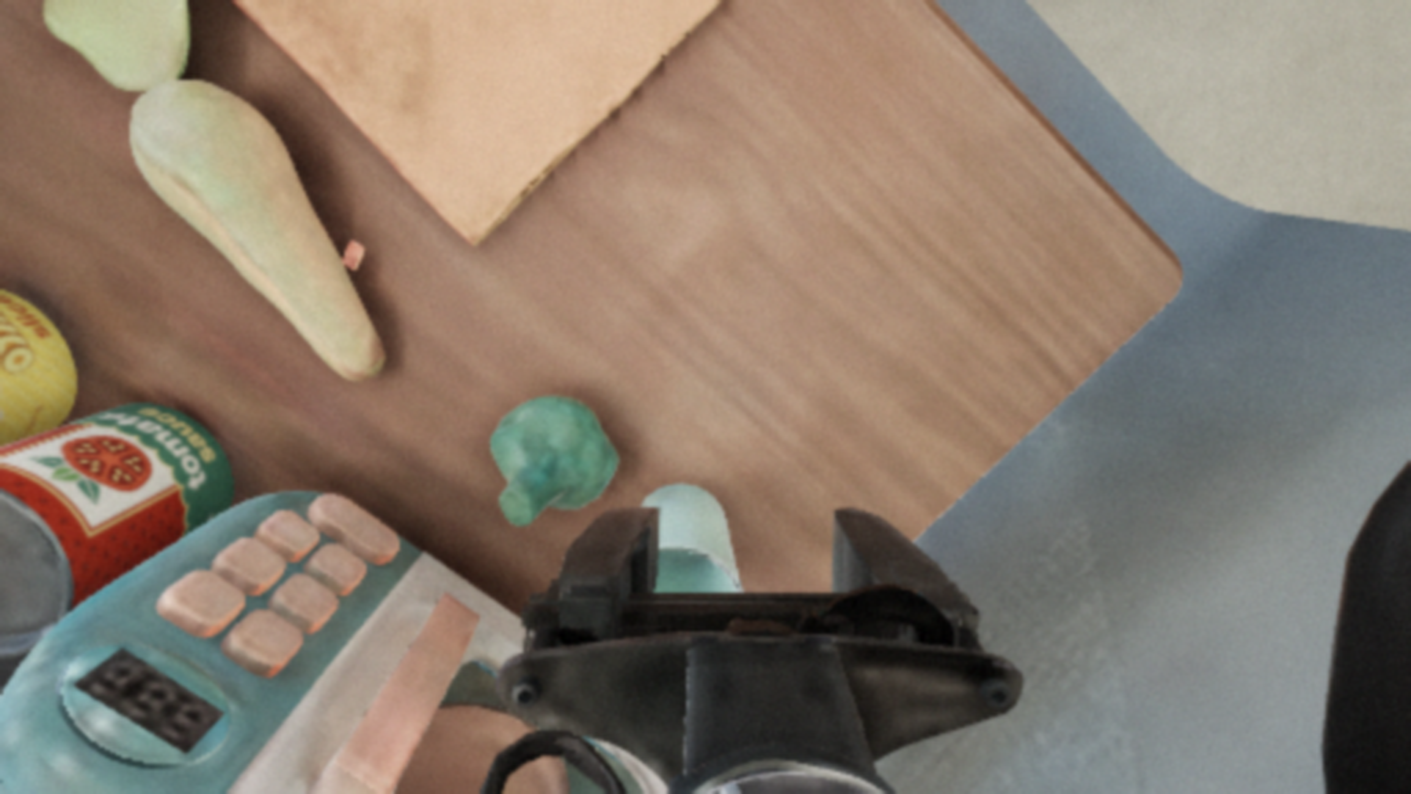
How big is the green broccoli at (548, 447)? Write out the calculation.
True span ≈ 4.6 cm
Opposite edges: (533, 399), (568, 509)
Span in the image = √((568 − 533)² + (509 − 399)²) = 115 px
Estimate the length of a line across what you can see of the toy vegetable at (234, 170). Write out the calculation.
True span ≈ 4.3 cm
Opposite edges: (176, 212), (281, 137)
Span in the image = √((281 − 176)² + (212 − 137)²) = 129 px
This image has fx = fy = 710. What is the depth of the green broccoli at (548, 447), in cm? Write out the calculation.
Depth = focal length × true span / span in the image = 710 × 4.6 / 115 = 28.4 cm
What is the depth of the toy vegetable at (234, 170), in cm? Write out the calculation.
Depth = focal length × true span / span in the image = 710 × 4.3 / 129 = 23.7 cm
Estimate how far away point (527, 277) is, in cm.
28.4
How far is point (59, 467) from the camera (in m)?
0.242
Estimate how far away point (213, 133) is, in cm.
23.6
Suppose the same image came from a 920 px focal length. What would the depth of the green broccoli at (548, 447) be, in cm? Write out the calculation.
Depth = focal length × true span / span in the image = 920 × 4.6 / 115 = 36.8 cm
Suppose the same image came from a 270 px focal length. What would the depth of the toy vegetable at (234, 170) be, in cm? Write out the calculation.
Depth = focal length × true span / span in the image = 270 × 4.3 / 129 = 9.0 cm
